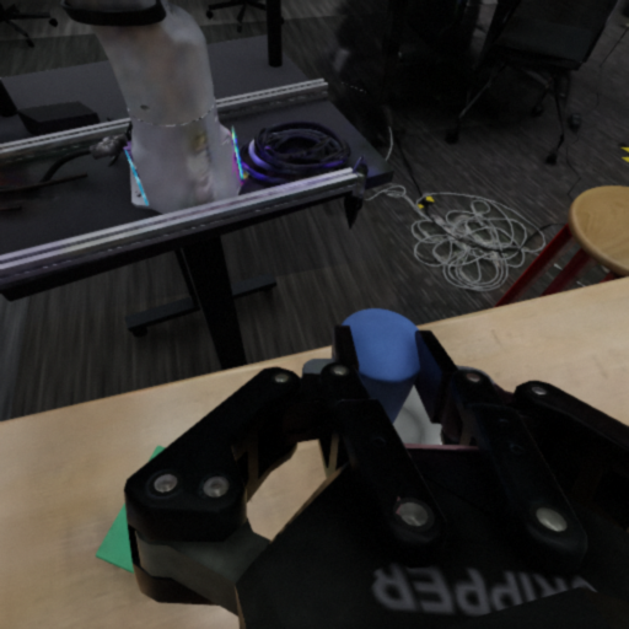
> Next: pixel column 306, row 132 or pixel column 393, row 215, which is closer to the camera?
pixel column 306, row 132
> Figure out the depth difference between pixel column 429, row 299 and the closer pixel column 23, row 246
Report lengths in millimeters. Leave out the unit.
1152
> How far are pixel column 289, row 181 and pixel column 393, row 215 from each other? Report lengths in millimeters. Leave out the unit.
1452
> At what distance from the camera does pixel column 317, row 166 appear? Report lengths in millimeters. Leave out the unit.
618
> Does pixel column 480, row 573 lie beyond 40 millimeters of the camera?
Yes
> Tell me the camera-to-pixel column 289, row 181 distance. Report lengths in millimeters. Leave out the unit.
623
